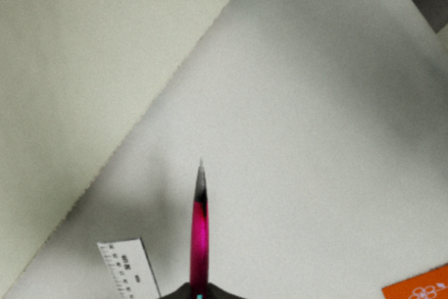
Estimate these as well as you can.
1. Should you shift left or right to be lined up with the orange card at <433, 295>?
Right.
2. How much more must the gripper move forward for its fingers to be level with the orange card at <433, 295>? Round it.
11 cm.
